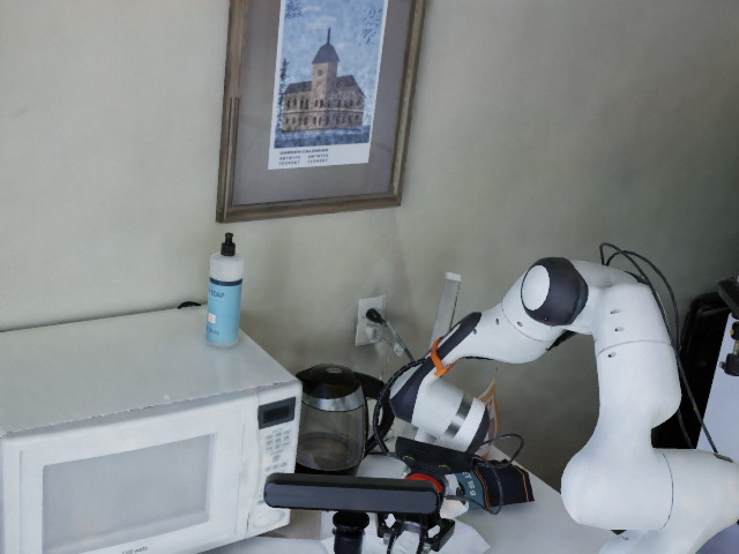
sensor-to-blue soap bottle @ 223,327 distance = 2.04 meters.
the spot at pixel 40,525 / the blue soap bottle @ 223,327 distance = 0.49 meters.
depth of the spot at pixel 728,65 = 2.93 meters.
